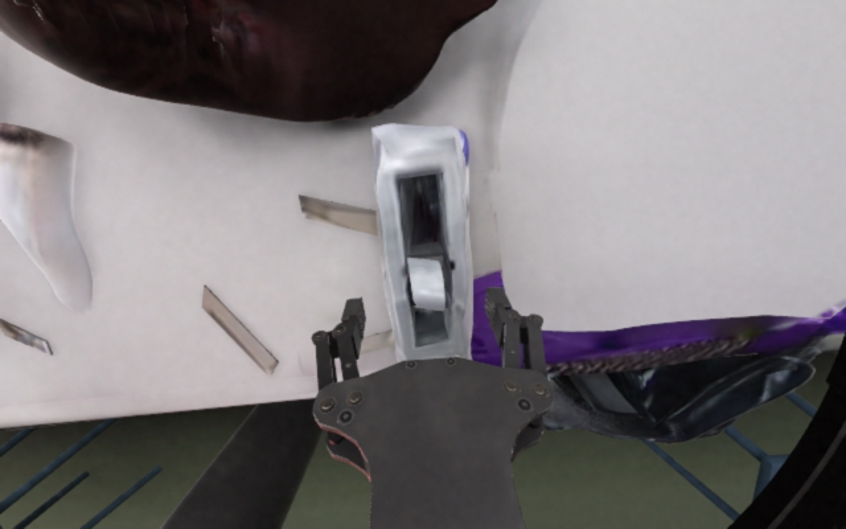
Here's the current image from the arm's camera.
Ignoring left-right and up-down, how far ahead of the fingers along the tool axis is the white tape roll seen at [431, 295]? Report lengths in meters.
about 0.02m
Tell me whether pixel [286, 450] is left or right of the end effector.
left
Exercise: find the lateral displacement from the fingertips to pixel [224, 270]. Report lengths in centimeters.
left by 19cm
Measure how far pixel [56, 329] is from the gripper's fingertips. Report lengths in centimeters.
about 41cm
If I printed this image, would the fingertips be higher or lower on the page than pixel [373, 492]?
higher
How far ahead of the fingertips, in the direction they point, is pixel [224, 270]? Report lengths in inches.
about 5in
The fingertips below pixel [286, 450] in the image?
no
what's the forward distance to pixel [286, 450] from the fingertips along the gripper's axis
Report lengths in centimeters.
about 9cm
